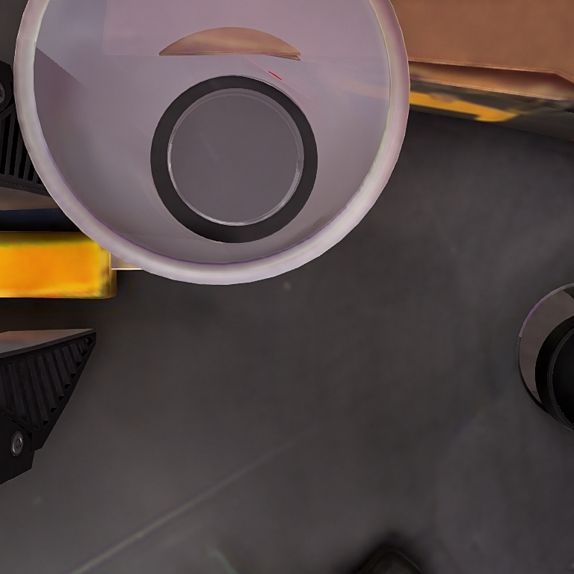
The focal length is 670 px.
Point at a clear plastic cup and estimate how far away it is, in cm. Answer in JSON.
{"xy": [76, 64], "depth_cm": 13.5}
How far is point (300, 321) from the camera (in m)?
0.22
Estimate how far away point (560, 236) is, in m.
0.23
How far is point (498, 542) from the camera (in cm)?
22.8
